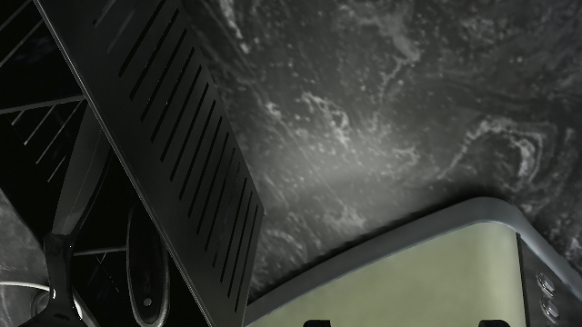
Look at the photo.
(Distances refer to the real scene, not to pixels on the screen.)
I'd like to know the distance between the spot at pixel (476,282) and the spot at pixel (567,173).
Between the spot at pixel (476,282) and the spot at pixel (567,173), the distance is 9 cm.

What's the depth of the spot at pixel (530,0) in this frame?
As far as I can tell, the spot at pixel (530,0) is 30 cm from the camera.

I'd like the distance from the camera to the spot at pixel (479,297).
The camera is separated from the spot at pixel (479,297) by 32 cm.

The spot at pixel (187,222): less than 20 cm from camera?
No

Check whether the distance from the camera to the spot at pixel (22,187) is below 10 cm.
No

So how far away from us is the spot at pixel (476,282) in this picture?
The range from the camera to the spot at pixel (476,282) is 33 cm.

Estimate the distance between the camera and the spot at pixel (204,292).
The depth at the spot at pixel (204,292) is 30 cm.

